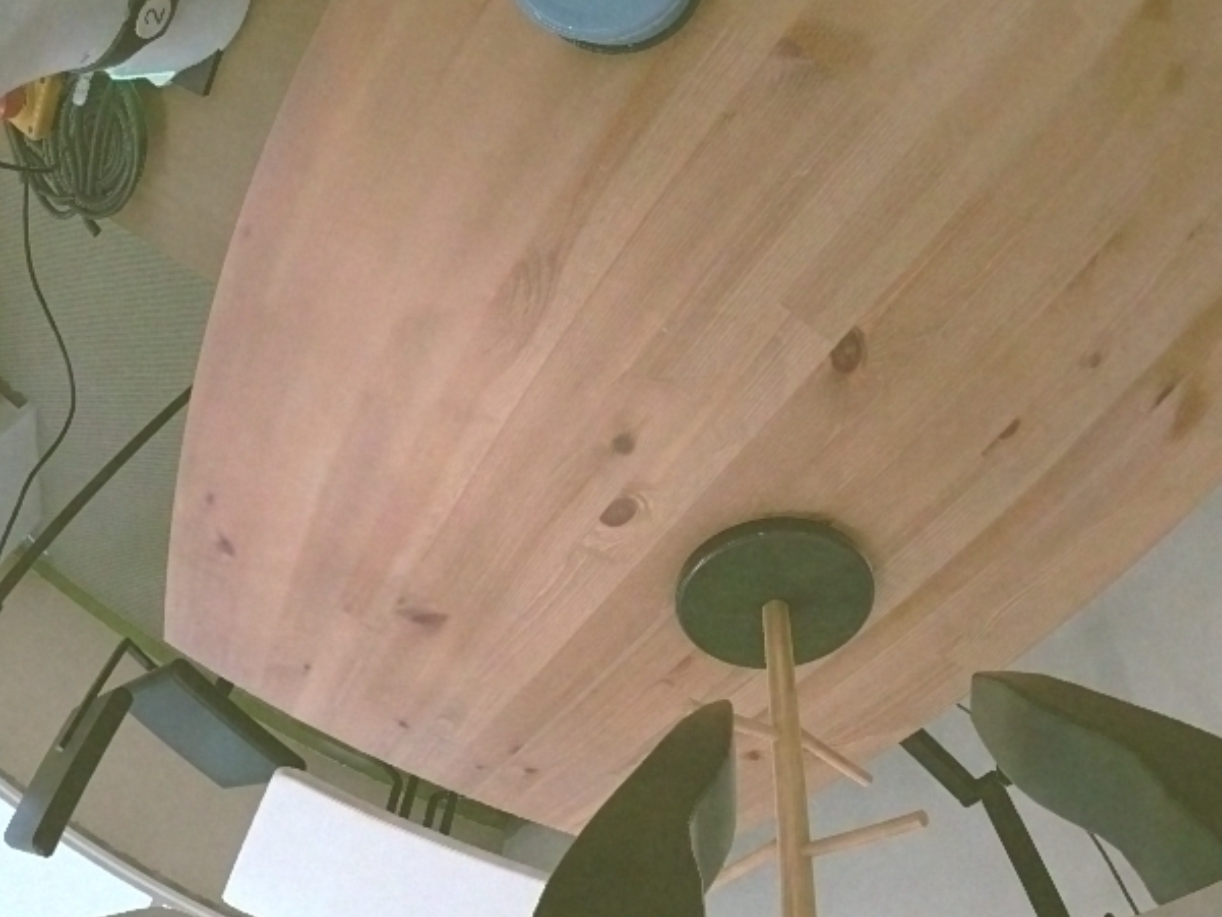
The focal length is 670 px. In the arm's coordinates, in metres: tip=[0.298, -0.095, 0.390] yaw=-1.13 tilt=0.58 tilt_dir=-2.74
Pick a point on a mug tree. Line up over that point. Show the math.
Mug tree: pixel (814, 598)
Going straight down, the gripper lands at: (758, 288)
Gap right in the image ≈ 0.039 m
Gap up in the image ≈ -0.238 m
Image right, in the arm's axes = (cos(yaw), sin(yaw)) = (cos(-1.13), sin(-1.13)) = (0.427, -0.904)
Image up, in the arm's axes = (-sin(yaw), cos(yaw)) = (0.904, 0.427)
Move = gap right × image right + gap up × image up = 0.039 × (0.427, -0.904) + (-0.238) × (0.904, 0.427) = (-0.198, -0.137) m
Goal = tip + move = (0.298, -0.095) + (-0.198, -0.137) = (0.100, -0.232) m
Length of the move = √((-0.198)² + (-0.137)²) = 0.241 m
Already lined up (within 0.02 m)? 0.241 ≥ 0.02, so no
